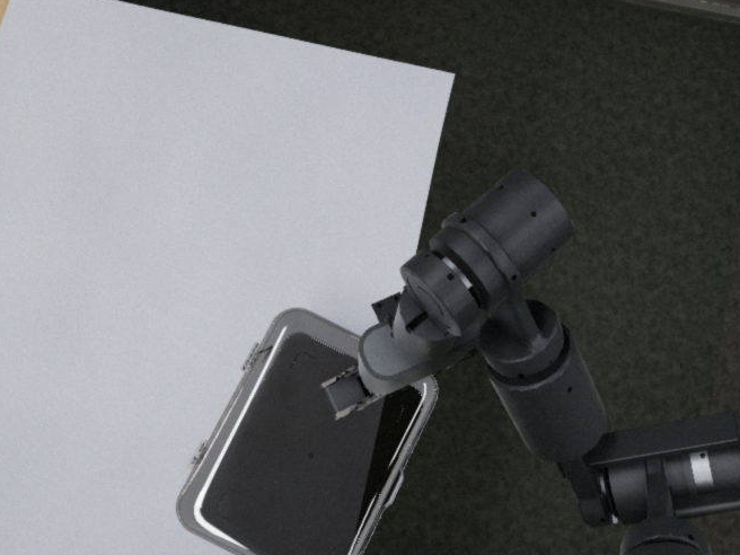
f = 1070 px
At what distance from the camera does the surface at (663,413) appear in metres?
1.82 meters
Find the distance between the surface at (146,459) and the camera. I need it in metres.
1.09 meters
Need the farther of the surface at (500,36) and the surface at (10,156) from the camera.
The surface at (500,36)
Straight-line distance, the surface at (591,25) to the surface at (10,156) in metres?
1.21 meters
